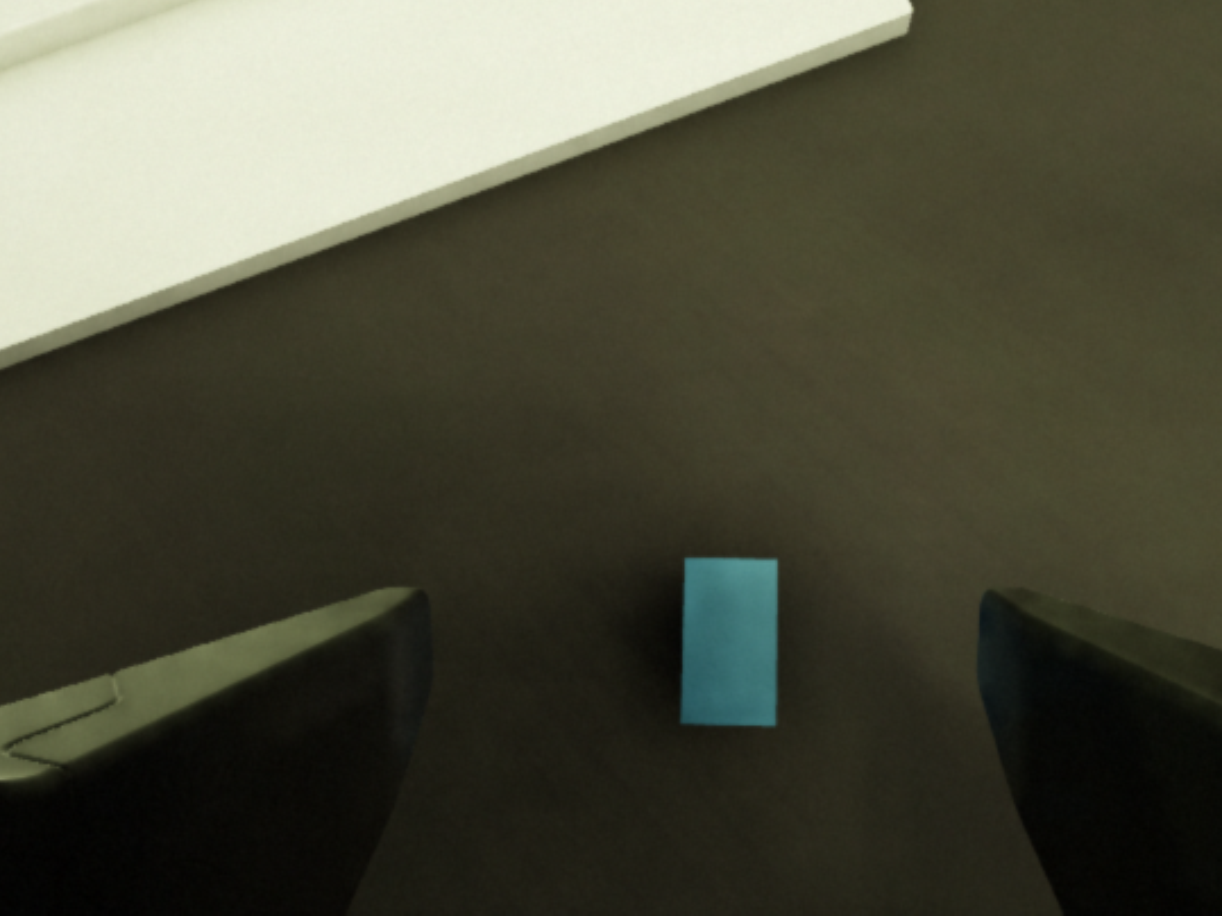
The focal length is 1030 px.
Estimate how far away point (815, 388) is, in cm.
16.5
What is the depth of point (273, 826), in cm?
7.2
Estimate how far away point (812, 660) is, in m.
0.156
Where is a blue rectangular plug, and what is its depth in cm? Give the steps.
Pixel: (740, 629)
Edge pixels: (727, 725), (732, 557)
Apparent size = √((732 − 727)² + (725 − 557)²) = 168 px
Actual size ≈ 2.1 cm
Depth = focal length × actual size / apparent size = 1030 × 2.1 / 168 = 12.9 cm
